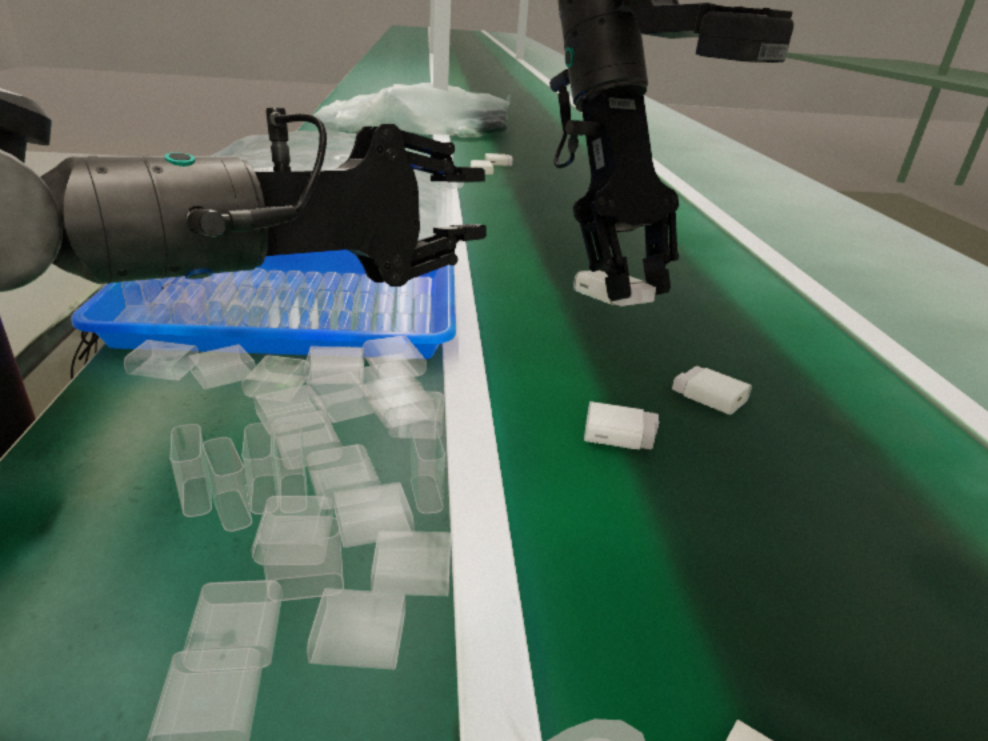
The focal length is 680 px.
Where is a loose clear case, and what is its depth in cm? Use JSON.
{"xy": [226, 608], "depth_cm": 34.0}
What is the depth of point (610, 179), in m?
0.498
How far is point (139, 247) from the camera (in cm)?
30.8
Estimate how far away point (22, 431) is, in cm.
53.2
